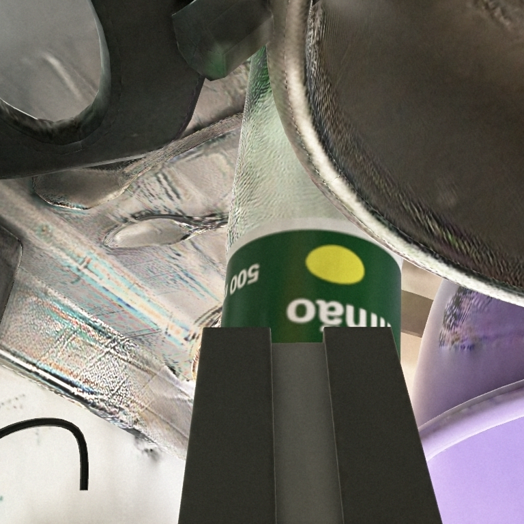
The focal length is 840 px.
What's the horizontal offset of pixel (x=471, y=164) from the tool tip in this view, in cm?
right: 5.3 centimeters
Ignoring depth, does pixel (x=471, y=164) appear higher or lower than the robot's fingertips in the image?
higher
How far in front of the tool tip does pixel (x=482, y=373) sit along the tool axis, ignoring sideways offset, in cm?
15.6 centimeters
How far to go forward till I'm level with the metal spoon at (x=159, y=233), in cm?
33.6 centimeters
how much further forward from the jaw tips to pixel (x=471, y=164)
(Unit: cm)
12.8 centimeters
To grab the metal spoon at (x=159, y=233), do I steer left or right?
left
